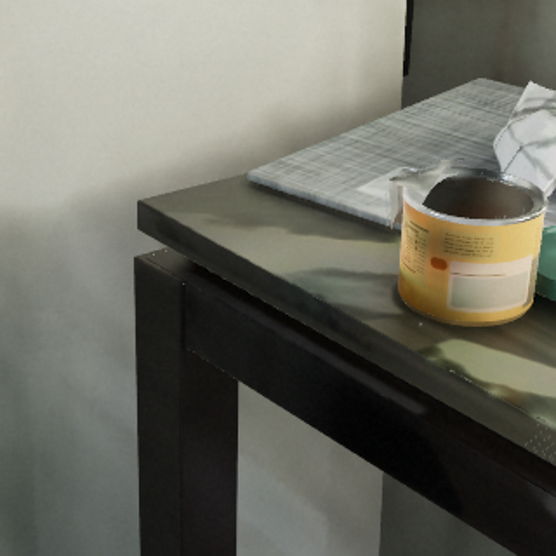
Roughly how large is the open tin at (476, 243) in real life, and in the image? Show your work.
Real size ~ 8.0 cm
Endpoints: (401, 233), (538, 253)
Size in the image = sqrt((538 - 401)**2 + (253 - 233)**2) = 138 px
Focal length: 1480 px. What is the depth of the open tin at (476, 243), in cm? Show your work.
Distance = focal length * real size / size in the image = 1480 * 8.0 / 138 = 85.8 cm
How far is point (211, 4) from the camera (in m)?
1.13
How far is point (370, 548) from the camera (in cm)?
151.1
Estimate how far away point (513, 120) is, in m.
1.10
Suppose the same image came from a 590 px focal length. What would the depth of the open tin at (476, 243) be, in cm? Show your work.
Distance = focal length * real size / size in the image = 590 * 8.0 / 138 = 34.2 cm
